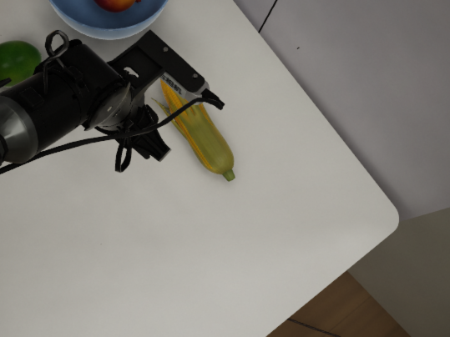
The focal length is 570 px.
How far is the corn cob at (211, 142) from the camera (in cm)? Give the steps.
Real size ≈ 4.9 cm
Opposite edges: (195, 154), (221, 135)
Apparent size = √((221 - 195)² + (154 - 135)²) = 32 px
Depth = focal length × real size / apparent size = 570 × 4.9 / 32 = 87.3 cm
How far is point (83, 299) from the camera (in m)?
0.803
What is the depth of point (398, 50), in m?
0.708
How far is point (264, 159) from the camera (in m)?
0.900
